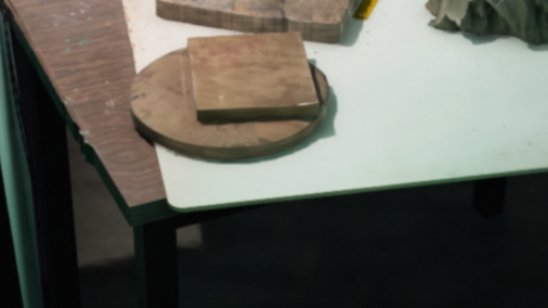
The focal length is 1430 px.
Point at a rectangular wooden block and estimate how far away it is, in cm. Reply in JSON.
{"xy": [256, 78], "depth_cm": 189.0}
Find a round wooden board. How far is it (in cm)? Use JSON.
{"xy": [170, 105], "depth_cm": 187.3}
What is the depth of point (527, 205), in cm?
287.0
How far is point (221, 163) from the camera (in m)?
1.801
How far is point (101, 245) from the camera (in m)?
2.790
